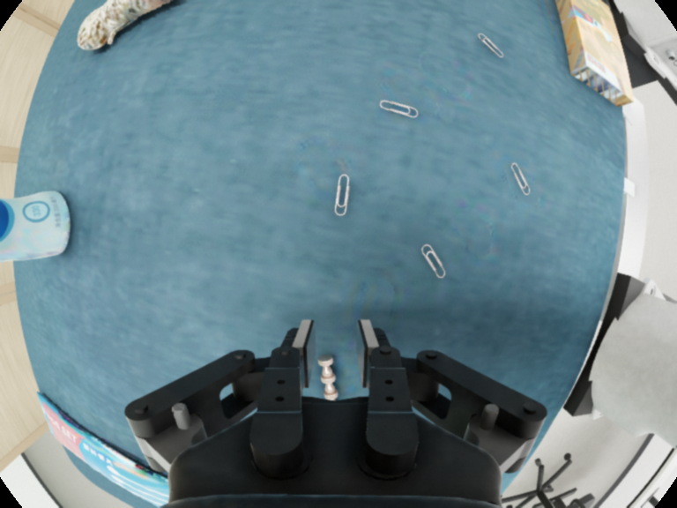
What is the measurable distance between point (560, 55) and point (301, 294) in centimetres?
33.9

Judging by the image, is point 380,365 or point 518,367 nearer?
point 380,365

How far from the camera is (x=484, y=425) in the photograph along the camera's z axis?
6.6 cm

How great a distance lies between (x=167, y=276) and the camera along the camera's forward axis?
19.6 centimetres

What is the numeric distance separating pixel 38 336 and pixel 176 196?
327mm

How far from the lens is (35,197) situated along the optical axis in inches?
5.77

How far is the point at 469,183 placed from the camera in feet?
0.611

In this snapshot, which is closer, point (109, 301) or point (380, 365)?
point (380, 365)

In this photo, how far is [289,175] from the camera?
18.6 cm

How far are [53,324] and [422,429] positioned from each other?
1.313ft

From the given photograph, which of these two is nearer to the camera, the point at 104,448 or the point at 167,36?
the point at 167,36

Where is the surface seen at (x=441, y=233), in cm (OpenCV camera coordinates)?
(7.4, -1.5, 19.1)

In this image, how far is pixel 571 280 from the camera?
19.7 cm

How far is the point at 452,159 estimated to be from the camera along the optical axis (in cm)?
18.4

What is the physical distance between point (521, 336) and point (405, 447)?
21.7 cm

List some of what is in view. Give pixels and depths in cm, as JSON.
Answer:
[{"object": "beaded rod", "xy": [329, 391], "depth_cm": 19.8}, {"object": "yellow box", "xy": [587, 63], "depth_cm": 14.1}]

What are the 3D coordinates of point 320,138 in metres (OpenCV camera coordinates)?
(-0.013, -0.080, 0.182)

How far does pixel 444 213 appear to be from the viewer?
7.46 inches
